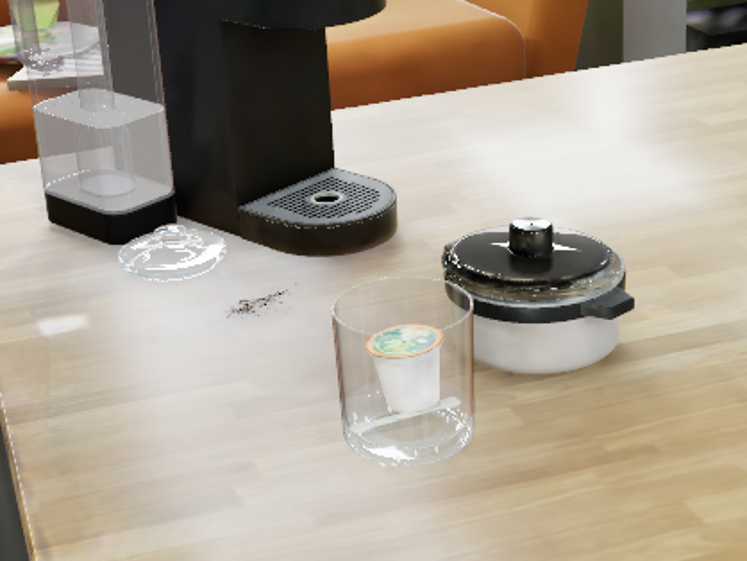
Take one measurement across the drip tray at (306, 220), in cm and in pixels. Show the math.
Physical size ≈ 13.5 cm
Opposite edges: (239, 221), (396, 206)
Apparent size = √((396 - 239)² + (221 - 206)²) = 158 px
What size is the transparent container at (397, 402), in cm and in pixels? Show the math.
Physical size ≈ 12.6 cm
Opposite edges: (402, 277), (402, 466)
Apparent size = 466 - 277 = 189 px
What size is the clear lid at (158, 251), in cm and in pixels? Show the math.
Physical size ≈ 9.3 cm
Opposite edges: (119, 251), (226, 251)
Apparent size = 226 - 119 = 107 px
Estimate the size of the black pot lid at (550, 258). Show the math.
Physical size ≈ 12.3 cm
Opposite edges: (441, 258), (619, 258)
Apparent size = 619 - 441 = 178 px
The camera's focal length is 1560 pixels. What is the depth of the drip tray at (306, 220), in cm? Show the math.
Depth = focal length × physical size / apparent size = 1560 × 13.5 / 158 = 133.3 cm
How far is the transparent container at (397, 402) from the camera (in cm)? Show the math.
Depth = focal length × physical size / apparent size = 1560 × 12.6 / 189 = 104.0 cm
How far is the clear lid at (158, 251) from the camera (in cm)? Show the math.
Depth = focal length × physical size / apparent size = 1560 × 9.3 / 107 = 135.6 cm
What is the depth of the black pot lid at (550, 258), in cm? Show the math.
Depth = focal length × physical size / apparent size = 1560 × 12.3 / 178 = 107.8 cm
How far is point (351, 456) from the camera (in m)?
1.002
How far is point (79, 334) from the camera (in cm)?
121.0
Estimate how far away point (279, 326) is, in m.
1.191
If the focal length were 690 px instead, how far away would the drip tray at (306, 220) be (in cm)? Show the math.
Depth = focal length × physical size / apparent size = 690 × 13.5 / 158 = 59.0 cm
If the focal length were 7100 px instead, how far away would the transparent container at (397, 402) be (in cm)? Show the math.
Depth = focal length × physical size / apparent size = 7100 × 12.6 / 189 = 473.3 cm
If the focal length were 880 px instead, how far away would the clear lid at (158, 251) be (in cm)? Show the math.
Depth = focal length × physical size / apparent size = 880 × 9.3 / 107 = 76.5 cm
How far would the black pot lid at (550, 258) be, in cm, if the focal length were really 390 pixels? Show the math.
Depth = focal length × physical size / apparent size = 390 × 12.3 / 178 = 26.9 cm
